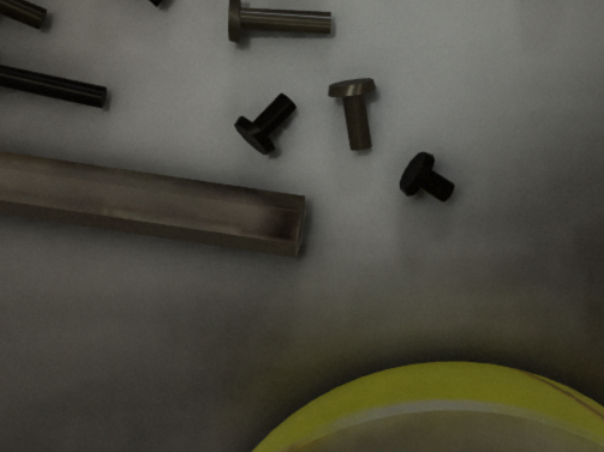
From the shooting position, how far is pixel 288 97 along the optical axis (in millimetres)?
110

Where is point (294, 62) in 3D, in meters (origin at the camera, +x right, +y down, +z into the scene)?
(-0.001, -0.015, 0.110)

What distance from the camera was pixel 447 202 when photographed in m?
0.11

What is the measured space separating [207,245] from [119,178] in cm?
1.0

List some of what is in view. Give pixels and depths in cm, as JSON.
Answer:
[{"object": "yellow white tape roll", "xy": [460, 449], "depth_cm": 8.6}]

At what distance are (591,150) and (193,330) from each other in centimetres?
4.0

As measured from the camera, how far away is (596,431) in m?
0.09

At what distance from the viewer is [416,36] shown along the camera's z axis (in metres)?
0.11

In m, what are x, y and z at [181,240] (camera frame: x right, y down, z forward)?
(-0.011, 0.001, 0.108)

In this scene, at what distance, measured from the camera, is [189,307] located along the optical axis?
4.39 inches

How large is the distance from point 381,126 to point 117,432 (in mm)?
37

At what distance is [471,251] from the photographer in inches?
4.25

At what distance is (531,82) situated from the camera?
107 millimetres

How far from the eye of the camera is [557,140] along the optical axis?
107mm
